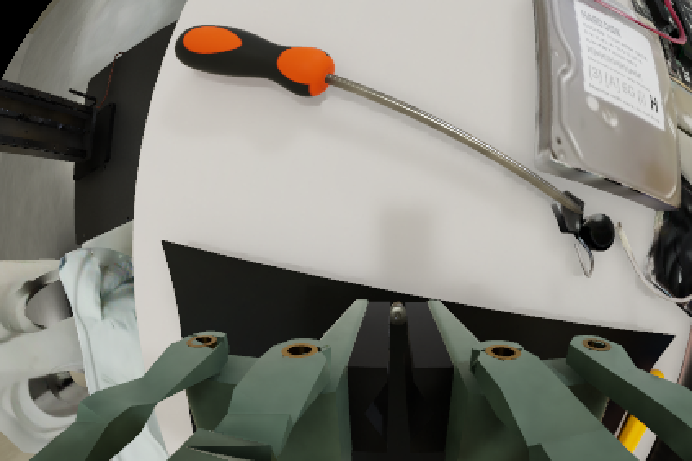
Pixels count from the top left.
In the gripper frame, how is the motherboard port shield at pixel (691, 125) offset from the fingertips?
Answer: 22.8 cm right; 13.0 cm up; 4.8 cm forward
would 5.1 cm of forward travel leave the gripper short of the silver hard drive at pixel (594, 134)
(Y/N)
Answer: N
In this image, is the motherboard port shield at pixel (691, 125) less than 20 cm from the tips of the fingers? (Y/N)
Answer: N
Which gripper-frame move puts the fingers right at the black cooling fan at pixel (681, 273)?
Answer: 20.0 cm right; 1.5 cm up; 4.4 cm forward
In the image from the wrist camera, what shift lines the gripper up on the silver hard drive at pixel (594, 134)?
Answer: 10.2 cm right; 8.8 cm up
